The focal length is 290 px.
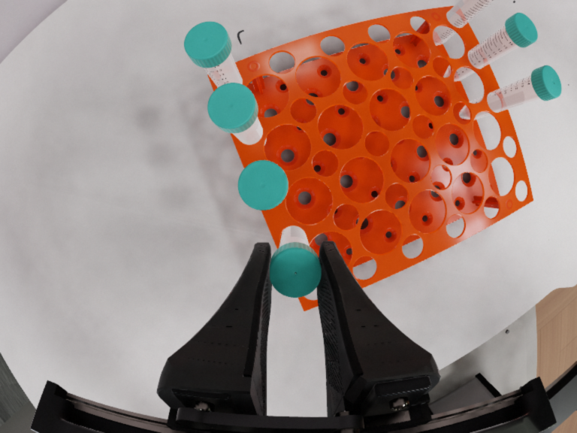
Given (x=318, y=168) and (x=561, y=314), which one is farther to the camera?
(x=561, y=314)

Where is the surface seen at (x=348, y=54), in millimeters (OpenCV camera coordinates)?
(50, -136, 218)

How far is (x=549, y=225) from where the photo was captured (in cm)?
24.3

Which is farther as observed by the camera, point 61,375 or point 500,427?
point 61,375

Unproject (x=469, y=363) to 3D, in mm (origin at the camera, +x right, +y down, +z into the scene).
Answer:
(370, 300, 469)

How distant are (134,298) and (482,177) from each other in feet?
1.037

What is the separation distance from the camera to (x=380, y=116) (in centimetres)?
22.4

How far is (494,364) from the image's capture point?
472 mm

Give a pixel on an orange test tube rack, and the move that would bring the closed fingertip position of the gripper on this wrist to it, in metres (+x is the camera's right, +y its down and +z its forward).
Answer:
(382, 141), offset (0.073, -0.078, 0.098)

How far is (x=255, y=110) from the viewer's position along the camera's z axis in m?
0.121

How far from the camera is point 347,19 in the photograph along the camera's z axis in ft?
0.733

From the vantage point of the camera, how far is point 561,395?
23.2cm

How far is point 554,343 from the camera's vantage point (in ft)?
3.520

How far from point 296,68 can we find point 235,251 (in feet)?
0.500

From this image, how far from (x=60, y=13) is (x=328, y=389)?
17.21 inches

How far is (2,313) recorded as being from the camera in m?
0.255

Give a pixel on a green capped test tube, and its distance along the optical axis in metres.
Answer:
[504,43], 0.130 metres

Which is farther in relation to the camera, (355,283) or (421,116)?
(421,116)

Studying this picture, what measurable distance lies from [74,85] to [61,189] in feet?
0.360
